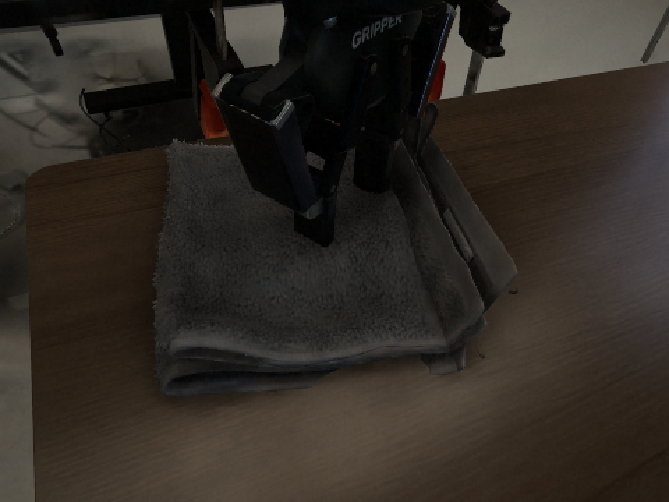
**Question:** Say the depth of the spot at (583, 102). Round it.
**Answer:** 43 cm

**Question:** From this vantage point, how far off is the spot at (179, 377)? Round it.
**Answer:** 23 cm

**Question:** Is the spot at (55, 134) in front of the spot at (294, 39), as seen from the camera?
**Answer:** no

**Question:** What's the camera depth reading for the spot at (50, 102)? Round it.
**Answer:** 161 cm

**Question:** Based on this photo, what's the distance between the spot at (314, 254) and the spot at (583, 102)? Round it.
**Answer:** 31 cm

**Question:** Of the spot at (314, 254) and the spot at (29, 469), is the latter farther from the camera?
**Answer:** yes

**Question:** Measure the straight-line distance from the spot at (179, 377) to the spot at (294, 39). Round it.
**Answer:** 15 cm

